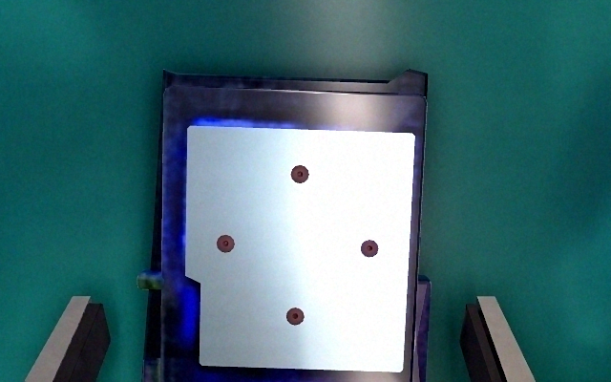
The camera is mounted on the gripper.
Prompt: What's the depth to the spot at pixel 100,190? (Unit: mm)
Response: Roughly 152 millimetres

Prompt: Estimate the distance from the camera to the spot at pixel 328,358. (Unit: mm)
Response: Roughly 141 millimetres

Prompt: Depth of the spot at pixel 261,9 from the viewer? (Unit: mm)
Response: Roughly 147 millimetres

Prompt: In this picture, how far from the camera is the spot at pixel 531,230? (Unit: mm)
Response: Roughly 153 millimetres

